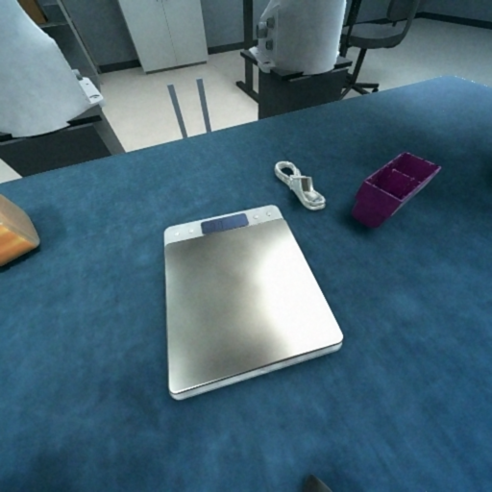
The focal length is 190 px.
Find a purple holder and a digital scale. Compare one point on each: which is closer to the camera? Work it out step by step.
Purple holder: at (384, 184), depth ≈ 17.1 cm
Digital scale: at (254, 293), depth ≈ 12.7 cm
Compare the depths: 12.7 < 17.1
Closer to the camera: digital scale
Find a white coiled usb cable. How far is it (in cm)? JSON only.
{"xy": [305, 187], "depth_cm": 17.5}
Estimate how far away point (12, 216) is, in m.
0.166
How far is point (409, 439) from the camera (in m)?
0.099
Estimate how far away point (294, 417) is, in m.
0.105
